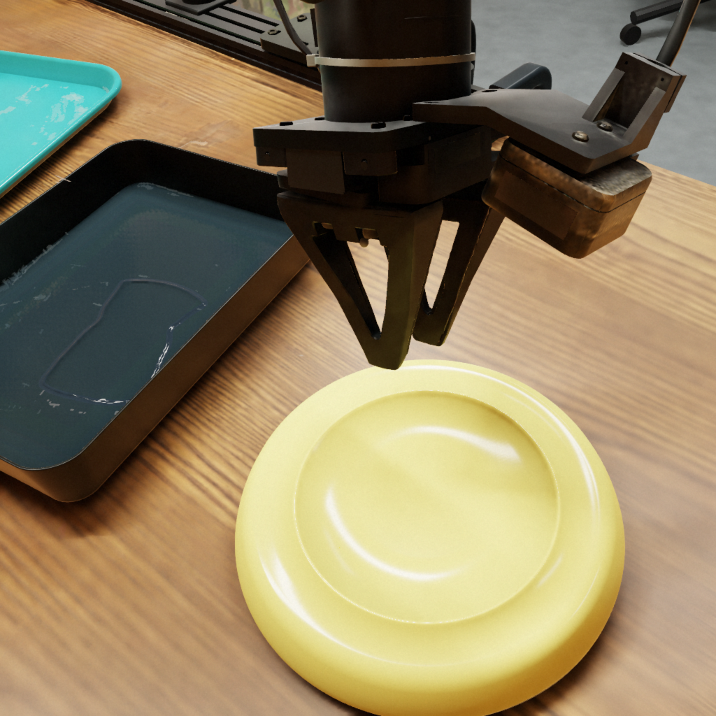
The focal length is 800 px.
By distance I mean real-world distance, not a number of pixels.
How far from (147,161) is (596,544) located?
16.98 inches

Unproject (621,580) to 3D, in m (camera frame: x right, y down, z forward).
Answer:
(0.123, 0.104, 0.374)

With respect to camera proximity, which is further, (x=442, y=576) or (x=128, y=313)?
(x=128, y=313)

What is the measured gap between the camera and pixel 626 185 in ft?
0.82

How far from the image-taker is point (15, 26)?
868mm

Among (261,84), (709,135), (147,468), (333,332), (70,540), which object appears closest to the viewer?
(70,540)

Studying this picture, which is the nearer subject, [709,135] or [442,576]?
[442,576]

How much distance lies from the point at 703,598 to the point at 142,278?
14.90 inches

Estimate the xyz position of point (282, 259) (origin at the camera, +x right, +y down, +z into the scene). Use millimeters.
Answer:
(-48, -62, 504)

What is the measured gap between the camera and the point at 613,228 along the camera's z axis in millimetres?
261

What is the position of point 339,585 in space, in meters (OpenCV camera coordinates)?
(-0.008, 0.098, 0.344)

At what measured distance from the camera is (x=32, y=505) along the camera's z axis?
1.384 ft

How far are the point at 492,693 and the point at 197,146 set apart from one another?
50.5 cm

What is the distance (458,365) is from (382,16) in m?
0.19

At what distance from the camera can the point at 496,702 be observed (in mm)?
323

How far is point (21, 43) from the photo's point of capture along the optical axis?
2.744 feet

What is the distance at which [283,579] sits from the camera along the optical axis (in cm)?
34.8

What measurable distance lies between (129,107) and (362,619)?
55.7 centimetres

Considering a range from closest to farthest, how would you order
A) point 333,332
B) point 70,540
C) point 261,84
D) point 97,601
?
point 97,601, point 70,540, point 333,332, point 261,84

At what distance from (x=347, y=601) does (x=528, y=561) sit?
0.08 meters

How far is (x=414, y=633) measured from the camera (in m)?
0.33

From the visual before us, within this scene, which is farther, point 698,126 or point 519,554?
point 698,126

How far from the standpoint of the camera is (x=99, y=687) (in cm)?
35.1
